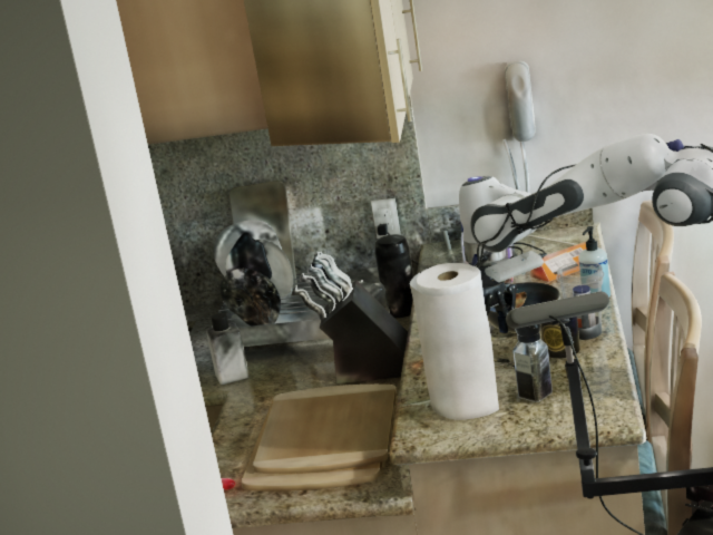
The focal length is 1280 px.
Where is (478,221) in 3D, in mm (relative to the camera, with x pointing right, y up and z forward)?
(248, 94, 2590)

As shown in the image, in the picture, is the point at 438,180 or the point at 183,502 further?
the point at 438,180

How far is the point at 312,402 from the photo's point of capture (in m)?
2.977

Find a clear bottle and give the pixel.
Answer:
(531, 356)

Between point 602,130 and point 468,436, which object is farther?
point 602,130

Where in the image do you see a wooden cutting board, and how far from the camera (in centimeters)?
(344, 417), 288.3 centimeters

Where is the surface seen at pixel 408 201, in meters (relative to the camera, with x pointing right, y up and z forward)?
(0.146, 0.186, 3.587)

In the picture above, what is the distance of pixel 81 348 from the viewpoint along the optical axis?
1.045 meters

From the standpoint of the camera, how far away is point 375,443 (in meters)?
2.748

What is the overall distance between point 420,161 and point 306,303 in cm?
68.4

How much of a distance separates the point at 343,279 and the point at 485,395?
0.614 meters

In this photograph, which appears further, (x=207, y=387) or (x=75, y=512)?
(x=207, y=387)

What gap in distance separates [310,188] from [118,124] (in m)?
2.563

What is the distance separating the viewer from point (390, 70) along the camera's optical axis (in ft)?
9.558

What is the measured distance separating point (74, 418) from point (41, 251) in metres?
0.150

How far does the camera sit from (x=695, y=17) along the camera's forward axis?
3.344m

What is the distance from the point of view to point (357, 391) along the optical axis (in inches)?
117.91

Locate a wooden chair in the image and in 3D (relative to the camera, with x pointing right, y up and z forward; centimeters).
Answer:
(674, 409), at (65.5, -29.3, 262.8)

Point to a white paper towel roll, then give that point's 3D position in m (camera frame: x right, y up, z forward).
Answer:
(445, 343), at (0.178, -0.153, 2.557)

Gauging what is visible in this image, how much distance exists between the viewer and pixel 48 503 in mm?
1104

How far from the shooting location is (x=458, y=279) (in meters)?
2.577
